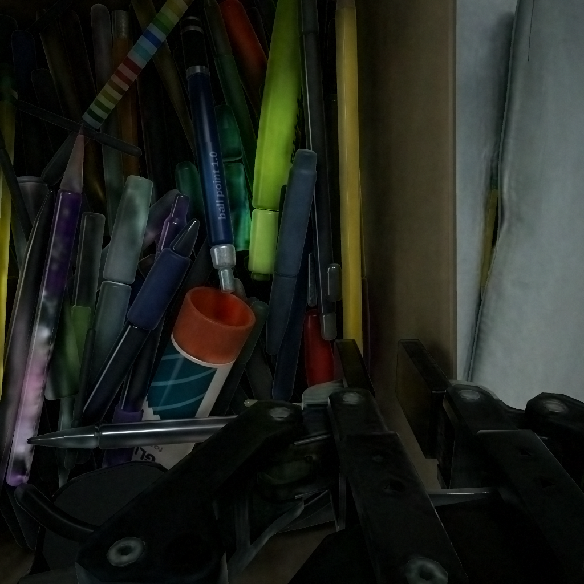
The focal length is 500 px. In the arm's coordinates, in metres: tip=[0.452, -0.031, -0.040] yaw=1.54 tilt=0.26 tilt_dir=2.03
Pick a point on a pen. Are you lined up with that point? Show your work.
Pen: at (308, 27)
Spot straight below the gripper: (354, 351)
Gap right in the picture ≈ -0.014 m
Gap up in the picture ≈ 0.116 m
Picture right, in the arm's axes = (cos(yaw), sin(yaw)) = (cos(1.54), sin(1.54)) = (0.031, 1.000)
Picture up, in the arm's axes = (-sin(yaw), cos(yaw)) = (-1.000, 0.031)
Move = gap right · picture right + gap up · picture up = -0.014 · (0.031, 1.000) + 0.116 · (-1.000, 0.031) = (-0.116, -0.010) m
Goal = tip + move = (0.452, -0.031) + (-0.116, -0.010) = (0.336, -0.041) m
Distance to move = √((-0.116)² + (-0.010)²) = 0.116 m
Lined up (within 0.02 m)? 0.116 ≥ 0.02, so no
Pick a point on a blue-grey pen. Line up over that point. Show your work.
Blue-grey pen: at (283, 282)
Spot straight below the gripper: (354, 351)
Gap right in the picture ≈ -0.024 m
Gap up in the picture ≈ 0.025 m
Picture right, in the arm's axes = (cos(yaw), sin(yaw)) = (cos(1.54), sin(1.54)) = (0.031, 1.000)
Picture up, in the arm's axes = (-sin(yaw), cos(yaw)) = (-1.000, 0.031)
Move = gap right · picture right + gap up · picture up = -0.024 · (0.031, 1.000) + 0.025 · (-1.000, 0.031) = (-0.026, -0.023) m
Goal = tip + move = (0.452, -0.031) + (-0.026, -0.023) = (0.426, -0.054) m
Distance to move = √((-0.026)² + (-0.023)²) = 0.035 m
Lined up already (within 0.02 m)? 0.035 ≥ 0.02, so no
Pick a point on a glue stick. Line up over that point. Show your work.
Glue stick: at (206, 362)
Spot straight below the gripper: (354, 351)
Gap right in the picture ≈ -0.055 m
Gap up in the picture ≈ -0.001 m
Picture right, in the arm's axes = (cos(yaw), sin(yaw)) = (cos(1.54), sin(1.54)) = (0.031, 1.000)
Picture up, in the arm's axes = (-sin(yaw), cos(yaw)) = (-1.000, 0.031)
Move = gap right · picture right + gap up · picture up = -0.055 · (0.031, 1.000) + (-0.001) · (-1.000, 0.031) = (-0.001, -0.055) m
Goal = tip + move = (0.452, -0.031) + (-0.001, -0.055) = (0.451, -0.086) m
Distance to move = √((-0.001)² + (-0.055)²) = 0.055 m
Lined up already (within 0.02 m)? 0.055 ≥ 0.02, so no
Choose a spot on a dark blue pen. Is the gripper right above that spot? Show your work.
Dark blue pen: at (193, 59)
Spot straight below the gripper: (354, 351)
Gap right in the picture ≈ -0.052 m
Gap up in the picture ≈ 0.108 m
Picture right, in the arm's axes = (cos(yaw), sin(yaw)) = (cos(1.54), sin(1.54)) = (0.031, 1.000)
Picture up, in the arm's axes = (-sin(yaw), cos(yaw)) = (-1.000, 0.031)
Move = gap right · picture right + gap up · picture up = -0.052 · (0.031, 1.000) + 0.108 · (-1.000, 0.031) = (-0.110, -0.049) m
Goal = tip + move = (0.452, -0.031) + (-0.110, -0.049) = (0.342, -0.080) m
Distance to move = √((-0.110)² + (-0.049)²) = 0.120 m
Lined up (within 0.02 m)? 0.120 ≥ 0.02, so no
